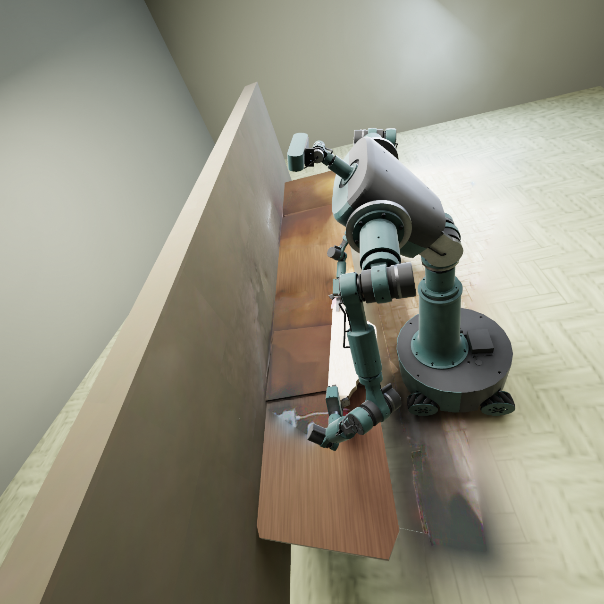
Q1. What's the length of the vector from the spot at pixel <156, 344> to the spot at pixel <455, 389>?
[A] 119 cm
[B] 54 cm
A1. [A]

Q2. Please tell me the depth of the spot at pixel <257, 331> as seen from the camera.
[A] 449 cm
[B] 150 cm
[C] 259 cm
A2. [B]

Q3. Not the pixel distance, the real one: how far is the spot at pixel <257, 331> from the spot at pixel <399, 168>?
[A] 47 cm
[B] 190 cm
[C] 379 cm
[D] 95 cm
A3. [D]

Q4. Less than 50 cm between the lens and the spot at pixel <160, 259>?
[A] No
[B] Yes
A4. [A]

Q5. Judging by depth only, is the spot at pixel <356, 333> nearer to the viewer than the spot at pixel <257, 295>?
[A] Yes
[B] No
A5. [A]

